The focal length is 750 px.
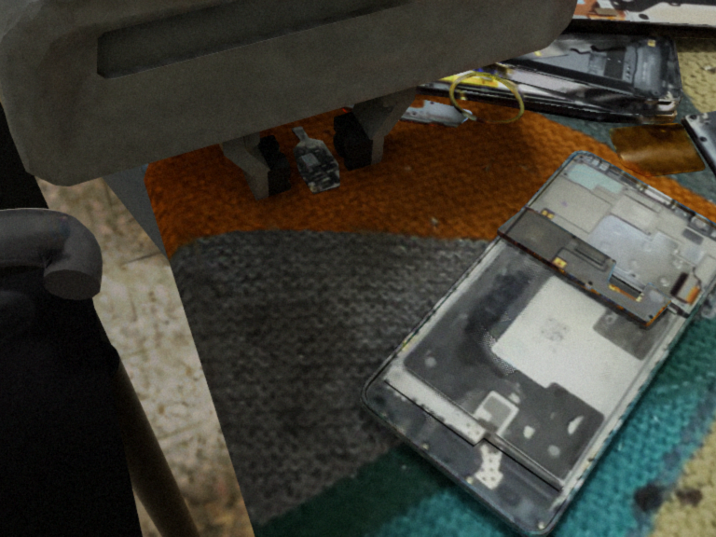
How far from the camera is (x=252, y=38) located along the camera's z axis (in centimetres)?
22.6

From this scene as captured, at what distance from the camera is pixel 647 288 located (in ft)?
0.905

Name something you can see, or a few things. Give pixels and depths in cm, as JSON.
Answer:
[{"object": "light grey bracket", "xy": [428, 112], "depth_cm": 33.1}, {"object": "phone chassis", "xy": [475, 374], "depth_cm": 25.7}, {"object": "small circuit board", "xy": [319, 157], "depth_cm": 31.3}]

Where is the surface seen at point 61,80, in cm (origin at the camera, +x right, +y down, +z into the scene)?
(-8.0, -5.1, 20.4)

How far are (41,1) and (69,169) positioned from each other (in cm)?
6.2

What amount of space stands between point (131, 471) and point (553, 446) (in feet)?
1.510

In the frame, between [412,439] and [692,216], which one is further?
[692,216]

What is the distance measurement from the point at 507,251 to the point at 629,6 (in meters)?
0.160

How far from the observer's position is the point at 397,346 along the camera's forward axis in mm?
260

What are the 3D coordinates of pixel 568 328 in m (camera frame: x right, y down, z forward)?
(0.076, 0.022, 0.269)

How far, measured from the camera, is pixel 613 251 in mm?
290

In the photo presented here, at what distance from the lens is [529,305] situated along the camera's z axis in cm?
27.4

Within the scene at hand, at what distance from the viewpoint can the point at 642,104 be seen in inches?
12.98

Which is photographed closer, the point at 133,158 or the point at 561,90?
the point at 133,158

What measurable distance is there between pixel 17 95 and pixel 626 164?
23.6cm

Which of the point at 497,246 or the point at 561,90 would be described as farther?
the point at 561,90

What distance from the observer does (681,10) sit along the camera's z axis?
1.200ft

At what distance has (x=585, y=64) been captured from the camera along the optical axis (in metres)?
0.342
